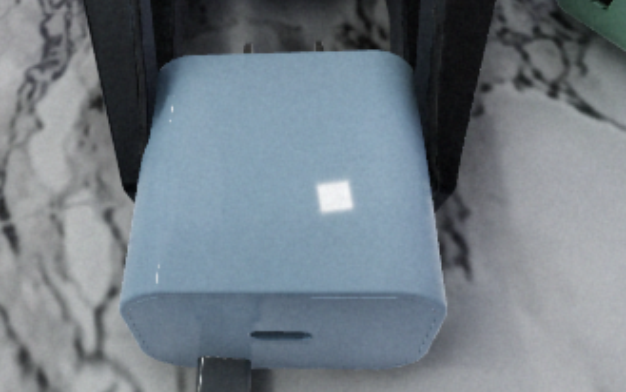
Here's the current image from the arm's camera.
Give an estimate of the distance between pixel (625, 183) and the light blue plug adapter located at (242, 254). Give it in mm. Reply in plain English.
Straight line: 82 mm.
I need to know: is pixel (453, 261) nearer the camera than the light blue plug adapter located at (242, 254) is? Return a boolean.
false
Tell me which of pixel (238, 231) and pixel (625, 183) is more distant from the lens. Reply in plain English.
Pixel (625, 183), by depth.
Which is nearer to the camera, would you say: pixel (379, 311) or pixel (489, 314)? Reply in plain English.
It looks like pixel (379, 311) is nearer.
What is the depth value of pixel (381, 265) (mm)? Reply in plain English.
It's about 73 mm away.
Now find how far pixel (379, 311) is from pixel (453, 261). Give it in mm. Reply in plain English.
About 36 mm apart.
